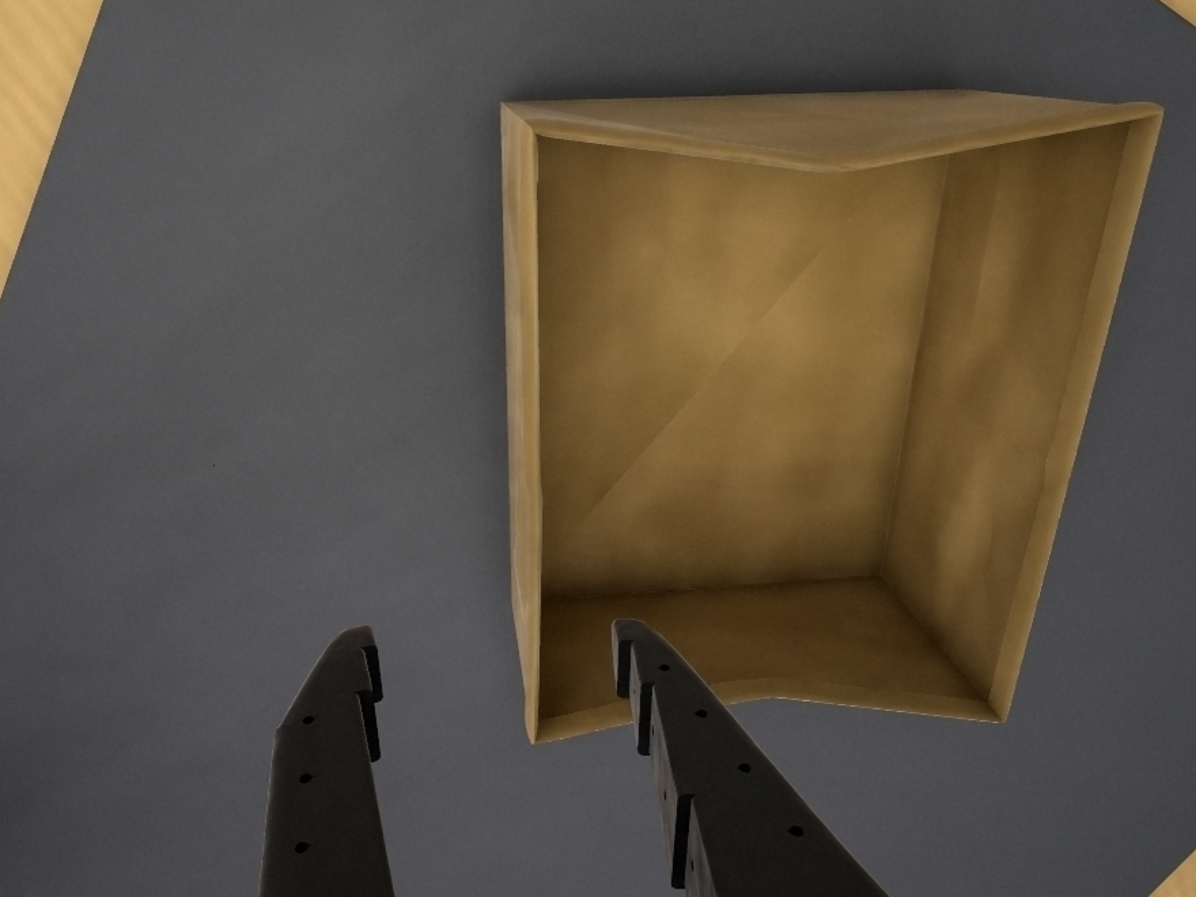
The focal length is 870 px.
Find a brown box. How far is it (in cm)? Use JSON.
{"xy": [745, 348], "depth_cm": 20.6}
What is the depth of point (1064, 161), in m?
0.159
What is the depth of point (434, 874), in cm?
26.1
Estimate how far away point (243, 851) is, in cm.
25.1
